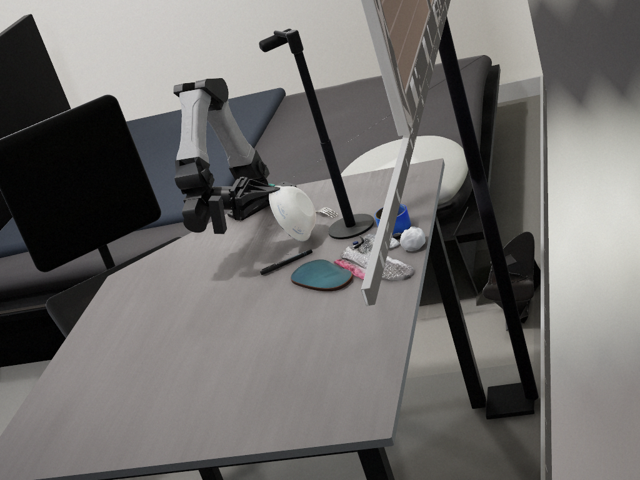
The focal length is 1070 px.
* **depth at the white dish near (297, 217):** 2.60 m
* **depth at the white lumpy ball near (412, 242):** 2.45 m
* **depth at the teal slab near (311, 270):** 2.50 m
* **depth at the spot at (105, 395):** 2.28 m
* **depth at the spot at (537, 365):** 3.21 m
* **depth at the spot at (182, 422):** 2.11 m
